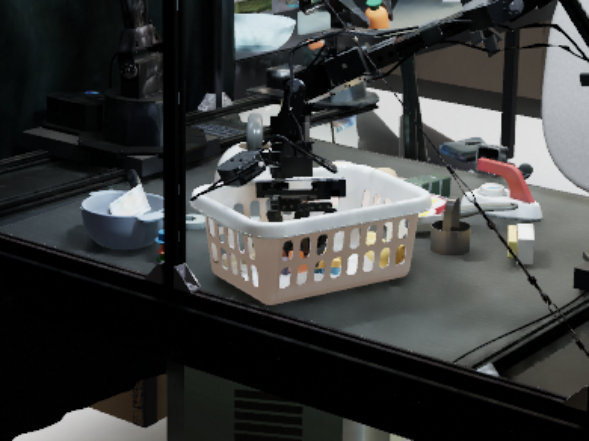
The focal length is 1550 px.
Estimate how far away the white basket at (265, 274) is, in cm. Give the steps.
Actual size ≈ 29.8 cm
Edges: (210, 253), (431, 206)
Size in pixels = sqrt((431 - 210)^2 + (253 - 206)^2) = 226 px
Depth = focal length * actual size / size in pixels = 1550 * 29.8 / 226 = 204.4 cm
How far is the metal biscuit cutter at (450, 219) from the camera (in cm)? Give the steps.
Actual size ≈ 8.0 cm
Edges: (450, 196), (450, 254)
Size in pixels = 254 - 196 = 58 px
Depth = focal length * actual size / size in pixels = 1550 * 8.0 / 58 = 213.8 cm
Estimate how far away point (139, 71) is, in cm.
245.2
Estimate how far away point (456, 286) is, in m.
2.010
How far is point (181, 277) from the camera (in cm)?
190.0
